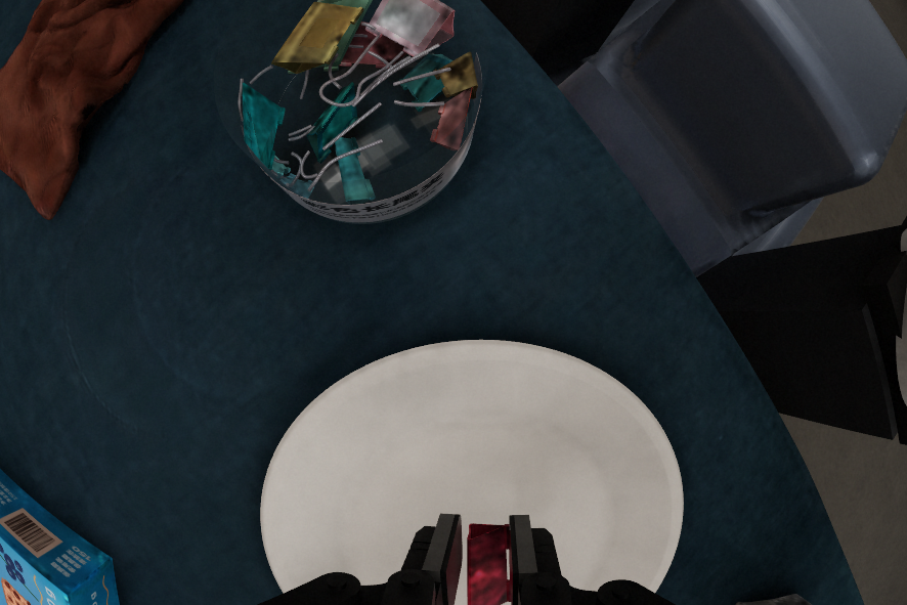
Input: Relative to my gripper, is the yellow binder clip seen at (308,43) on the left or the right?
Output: left
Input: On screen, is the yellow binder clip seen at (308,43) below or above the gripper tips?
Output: above
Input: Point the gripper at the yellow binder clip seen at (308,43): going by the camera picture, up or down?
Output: up
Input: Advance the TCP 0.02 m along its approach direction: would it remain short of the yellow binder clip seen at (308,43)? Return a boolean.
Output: false
